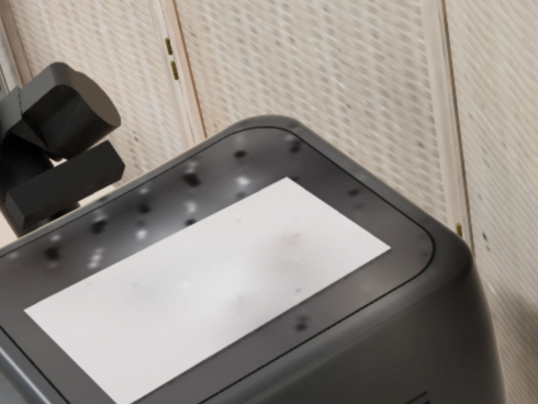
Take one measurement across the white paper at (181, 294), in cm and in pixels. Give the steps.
True size: about 19.9 cm
Edges: (72, 359), (330, 206)
Size in pixels = sqrt((330 - 72)^2 + (359 - 206)^2) = 300 px
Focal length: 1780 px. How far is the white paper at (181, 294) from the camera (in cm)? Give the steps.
Depth = focal length * true size / size in pixels = 1780 * 19.9 / 300 = 118.1 cm
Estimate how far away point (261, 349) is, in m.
1.07
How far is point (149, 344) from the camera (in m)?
1.09
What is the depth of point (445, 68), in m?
1.25
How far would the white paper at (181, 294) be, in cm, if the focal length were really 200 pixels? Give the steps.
Depth = focal length * true size / size in pixels = 200 * 19.9 / 300 = 13.3 cm
